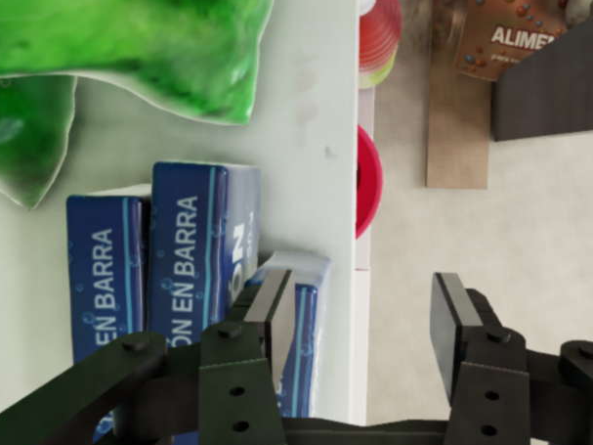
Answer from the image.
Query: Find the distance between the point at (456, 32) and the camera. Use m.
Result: approximately 1.096 m
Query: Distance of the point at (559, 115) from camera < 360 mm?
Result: no
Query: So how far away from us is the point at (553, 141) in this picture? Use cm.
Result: approximately 111.5 cm
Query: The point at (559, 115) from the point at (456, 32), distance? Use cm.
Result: approximately 45.5 cm
